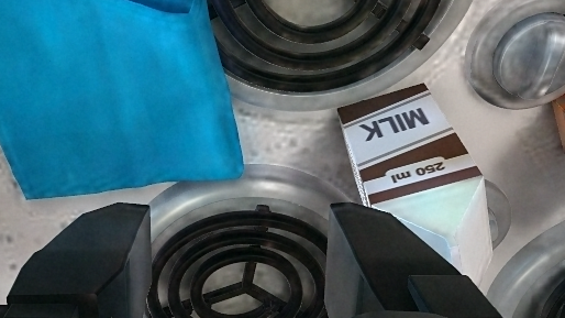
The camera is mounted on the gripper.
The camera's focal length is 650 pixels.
What's nearer the fingertips, the spot at pixel (259, 249) or the spot at pixel (552, 174)? Reply in plain English.
Out of the spot at pixel (259, 249) and the spot at pixel (552, 174), the TCP is closer to the spot at pixel (259, 249).

27 centimeters forward along the gripper axis — would that still leave it short of the spot at pixel (0, 229)?
no

How far do the fingertips need to slide left or right to match up with the spot at pixel (0, 229) (cm)? A rough figure will do. Reply in plain English.
Measured sideways from the fingers, the position of the spot at pixel (0, 229) is 11 centimeters left.

